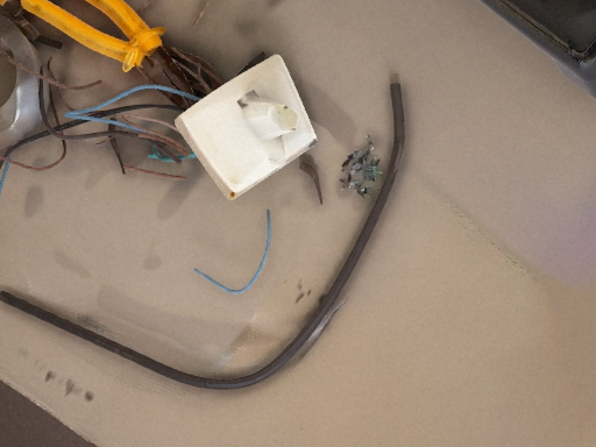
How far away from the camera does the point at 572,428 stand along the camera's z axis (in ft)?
5.560

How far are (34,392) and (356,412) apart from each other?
284 millimetres

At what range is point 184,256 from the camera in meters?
1.835

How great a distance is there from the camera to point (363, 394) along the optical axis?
5.754 ft

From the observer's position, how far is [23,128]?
1.883 metres

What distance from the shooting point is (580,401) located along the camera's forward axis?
169.9 cm

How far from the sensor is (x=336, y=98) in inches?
72.18

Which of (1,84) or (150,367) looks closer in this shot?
(150,367)

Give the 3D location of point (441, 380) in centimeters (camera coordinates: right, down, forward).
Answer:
(11.4, 12.4, 173.7)

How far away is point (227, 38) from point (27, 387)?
1.124ft

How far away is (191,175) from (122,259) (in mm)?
92

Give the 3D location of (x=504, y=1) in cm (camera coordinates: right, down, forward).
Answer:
(15.8, -16.9, 167.6)

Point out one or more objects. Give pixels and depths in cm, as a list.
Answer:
- yellow pliers [113,8]: 188.5 cm
- white plug adapter [269,122]: 176.6 cm

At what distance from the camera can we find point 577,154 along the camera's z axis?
1756 mm

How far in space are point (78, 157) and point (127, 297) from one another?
138mm

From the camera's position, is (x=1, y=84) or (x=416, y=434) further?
(x=1, y=84)

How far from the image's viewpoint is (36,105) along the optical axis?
74.21 inches
